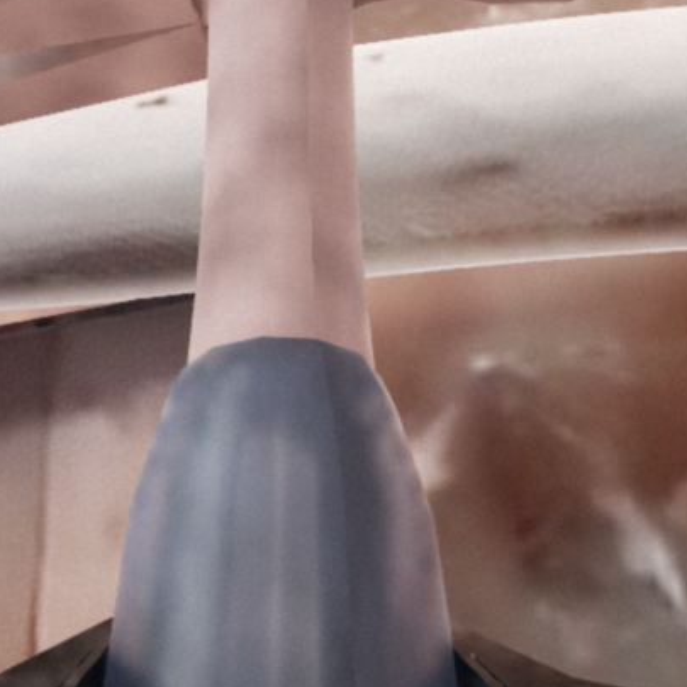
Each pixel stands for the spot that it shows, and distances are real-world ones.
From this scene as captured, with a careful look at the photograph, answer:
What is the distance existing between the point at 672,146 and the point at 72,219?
10.2cm

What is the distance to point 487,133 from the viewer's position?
14.6 centimetres

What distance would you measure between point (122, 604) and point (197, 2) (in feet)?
0.284

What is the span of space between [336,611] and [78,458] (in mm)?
98

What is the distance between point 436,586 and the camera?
0.277 ft

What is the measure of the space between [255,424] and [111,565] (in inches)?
3.03

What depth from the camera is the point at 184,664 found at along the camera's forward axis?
71 mm

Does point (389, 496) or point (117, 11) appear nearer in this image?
point (389, 496)

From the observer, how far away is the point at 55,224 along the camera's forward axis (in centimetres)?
15.2

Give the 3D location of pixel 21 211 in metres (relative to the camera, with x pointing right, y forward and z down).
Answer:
(-0.058, 0.152, -0.024)

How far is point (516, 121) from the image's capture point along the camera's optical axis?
146 millimetres

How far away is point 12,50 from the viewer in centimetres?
12.6

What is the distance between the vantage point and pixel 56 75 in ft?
0.430

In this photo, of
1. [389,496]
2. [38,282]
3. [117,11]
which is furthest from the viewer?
[38,282]

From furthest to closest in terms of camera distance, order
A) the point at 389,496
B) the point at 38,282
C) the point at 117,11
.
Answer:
the point at 38,282
the point at 117,11
the point at 389,496

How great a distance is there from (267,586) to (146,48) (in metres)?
0.089

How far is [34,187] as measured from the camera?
151 mm

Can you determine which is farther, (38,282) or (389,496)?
(38,282)

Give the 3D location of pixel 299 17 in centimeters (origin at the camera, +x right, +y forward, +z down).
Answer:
(-0.6, 11.2, -4.1)

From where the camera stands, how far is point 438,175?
0.148m

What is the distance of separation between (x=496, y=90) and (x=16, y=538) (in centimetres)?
11.4

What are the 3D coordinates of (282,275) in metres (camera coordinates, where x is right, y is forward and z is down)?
(-0.007, 0.094, -0.007)
